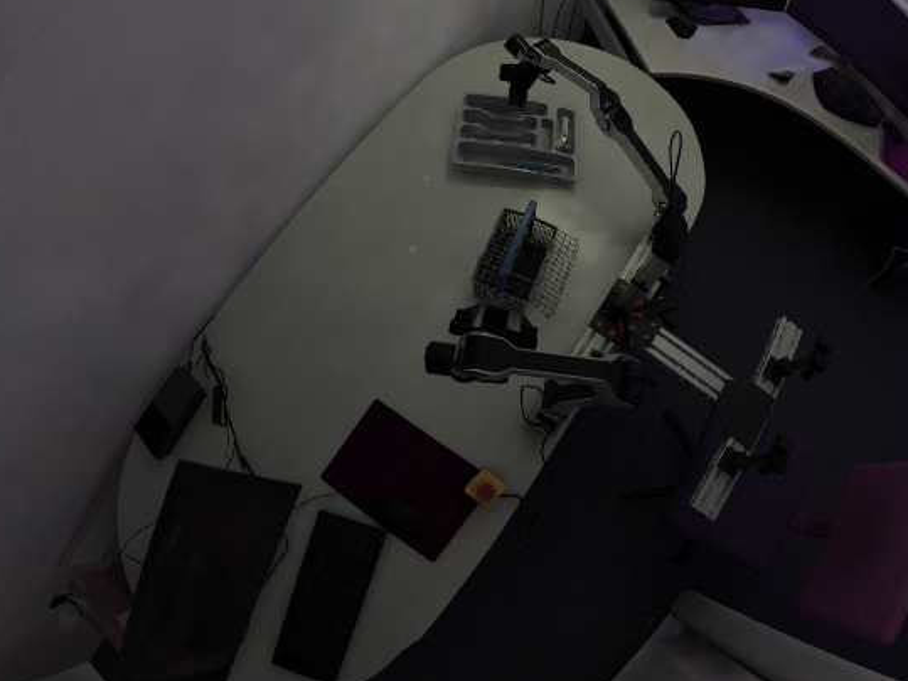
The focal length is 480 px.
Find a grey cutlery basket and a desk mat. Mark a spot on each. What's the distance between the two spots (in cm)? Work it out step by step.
Grey cutlery basket: at (511, 253), depth ~ 101.9 cm
Desk mat: at (373, 452), depth ~ 113.4 cm
Difference across the image ~ 56.7 cm
Depth difference = 113.4 - 101.9 = 11.5 cm
Total distance = sqrt(difference across the image**2 + depth difference**2) = sqrt(56.7**2 + 11.5**2) = 57.9 cm
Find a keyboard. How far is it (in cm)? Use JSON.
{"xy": [344, 577], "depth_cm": 103.3}
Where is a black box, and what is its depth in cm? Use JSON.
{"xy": [177, 402], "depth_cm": 116.4}
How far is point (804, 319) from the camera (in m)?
1.826
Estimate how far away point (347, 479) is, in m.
1.120
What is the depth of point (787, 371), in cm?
97.3
